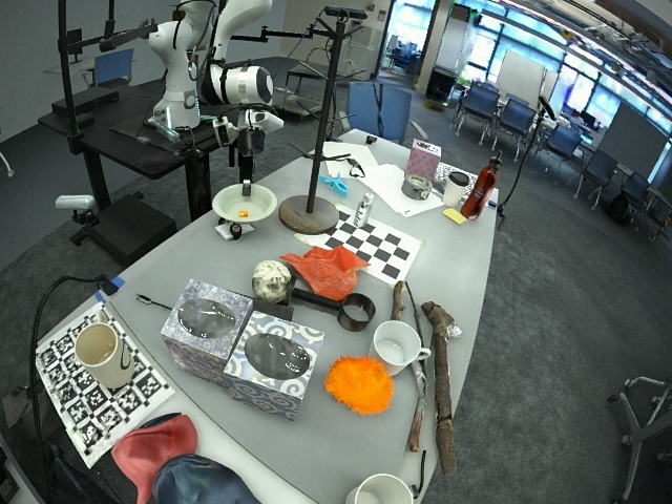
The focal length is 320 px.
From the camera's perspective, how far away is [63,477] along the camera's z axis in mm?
585

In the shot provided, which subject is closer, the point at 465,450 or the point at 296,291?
the point at 296,291

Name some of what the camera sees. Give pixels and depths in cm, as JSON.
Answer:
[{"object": "grey tissue box", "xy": [274, 385], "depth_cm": 37.6}, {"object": "orange fluffy toy", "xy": [366, 393], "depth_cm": 44.9}, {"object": "beige bowl", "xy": [257, 202], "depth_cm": 78.9}, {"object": "thick brown wood branch", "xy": [443, 389], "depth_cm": 52.1}]

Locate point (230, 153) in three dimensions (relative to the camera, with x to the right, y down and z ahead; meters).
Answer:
(-0.406, -0.378, 1.132)

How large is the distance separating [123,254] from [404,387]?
1.476 meters

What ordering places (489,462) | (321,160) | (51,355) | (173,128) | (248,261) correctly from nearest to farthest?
(51,355) < (248,261) < (321,160) < (173,128) < (489,462)

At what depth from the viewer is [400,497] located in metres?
0.337

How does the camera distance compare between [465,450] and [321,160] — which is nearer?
[321,160]

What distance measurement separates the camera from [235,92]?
26.90 inches

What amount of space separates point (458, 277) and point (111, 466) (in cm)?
139.8

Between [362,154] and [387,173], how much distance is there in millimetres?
160

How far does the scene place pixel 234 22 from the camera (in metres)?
0.606

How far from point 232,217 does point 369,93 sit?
1.626 meters

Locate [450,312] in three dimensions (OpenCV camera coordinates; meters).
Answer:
(0.272, 0.143, 0.707)

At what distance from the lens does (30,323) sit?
1077 millimetres

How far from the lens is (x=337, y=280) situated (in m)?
0.676

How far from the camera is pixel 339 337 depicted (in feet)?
1.973

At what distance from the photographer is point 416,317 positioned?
659 millimetres
